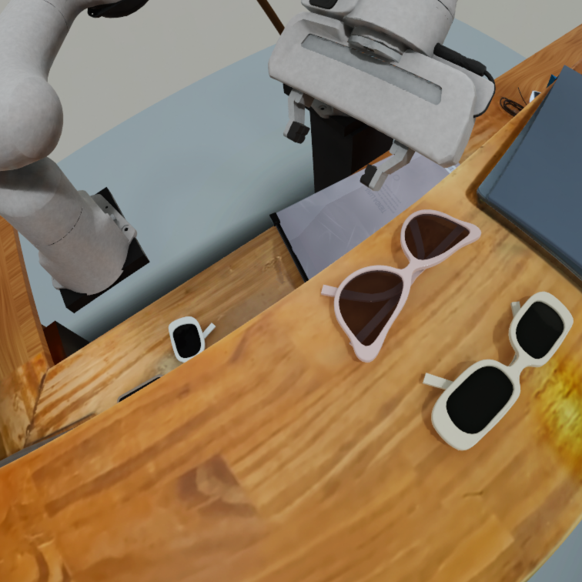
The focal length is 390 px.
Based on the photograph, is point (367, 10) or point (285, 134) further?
point (285, 134)

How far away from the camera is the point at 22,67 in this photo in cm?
30.2

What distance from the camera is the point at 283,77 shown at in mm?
321

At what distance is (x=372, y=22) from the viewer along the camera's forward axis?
0.792 feet

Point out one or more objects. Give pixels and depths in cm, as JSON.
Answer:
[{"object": "white rectangular sunglasses", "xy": [192, 339], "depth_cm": 55.2}, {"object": "cream rectangular sunglasses", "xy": [473, 416], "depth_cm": 26.1}, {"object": "pink cat eye sunglasses", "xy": [369, 305], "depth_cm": 30.2}]

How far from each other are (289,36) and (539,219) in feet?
0.972

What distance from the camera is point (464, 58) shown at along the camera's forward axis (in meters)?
0.245

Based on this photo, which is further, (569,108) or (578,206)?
(569,108)

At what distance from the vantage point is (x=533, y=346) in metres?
0.273

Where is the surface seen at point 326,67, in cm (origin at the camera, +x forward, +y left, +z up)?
(29.7, -3.4, 19.2)

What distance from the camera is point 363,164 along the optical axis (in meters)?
0.844

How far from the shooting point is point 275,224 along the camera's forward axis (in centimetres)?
64.8

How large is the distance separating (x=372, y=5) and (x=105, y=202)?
0.613 metres

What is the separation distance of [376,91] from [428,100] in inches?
1.72

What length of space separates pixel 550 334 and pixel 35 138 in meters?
0.514

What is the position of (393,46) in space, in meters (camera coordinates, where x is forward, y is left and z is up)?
(0.255, -0.086, 0.188)

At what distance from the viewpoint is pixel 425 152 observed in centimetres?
27.0

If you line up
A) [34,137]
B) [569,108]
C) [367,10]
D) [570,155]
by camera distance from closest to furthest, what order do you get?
[367,10]
[34,137]
[570,155]
[569,108]
